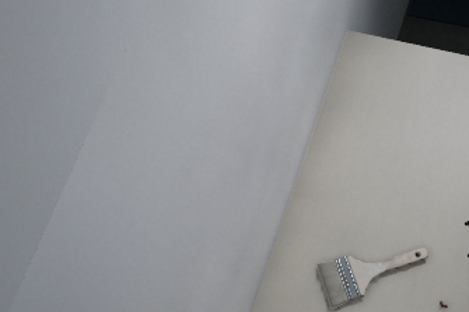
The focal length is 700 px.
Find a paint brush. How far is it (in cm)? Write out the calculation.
Pixel: (340, 276)
Opposite edges: (323, 286), (428, 251)
Size in the image = √((428 − 323)² + (286 − 251)²) = 111 px
Real size ≈ 23.5 cm
Depth = focal length × real size ÷ size in the image = 700 × 23.5 ÷ 111 = 148.2 cm
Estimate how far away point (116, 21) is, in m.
0.721
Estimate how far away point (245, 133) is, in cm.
119.7
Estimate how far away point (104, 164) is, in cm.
76.8
